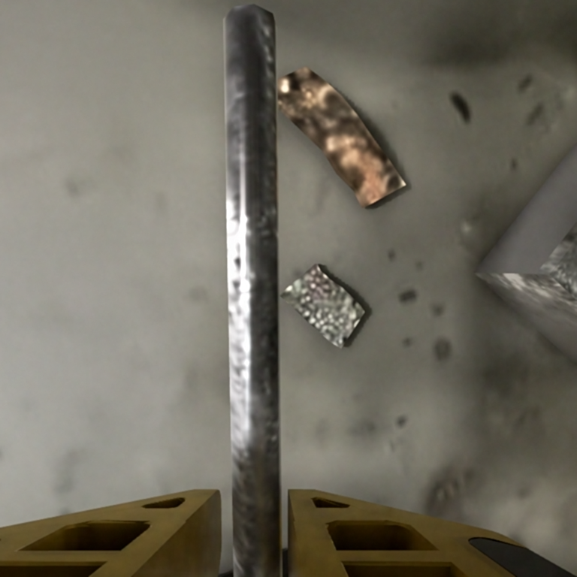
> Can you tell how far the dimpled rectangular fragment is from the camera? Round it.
Approx. 0.14 metres.
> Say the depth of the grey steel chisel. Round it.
Approx. 0.06 metres.
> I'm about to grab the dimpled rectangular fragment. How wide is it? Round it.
Approx. 0.02 metres.
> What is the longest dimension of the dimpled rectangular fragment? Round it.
Approx. 0.03 metres.
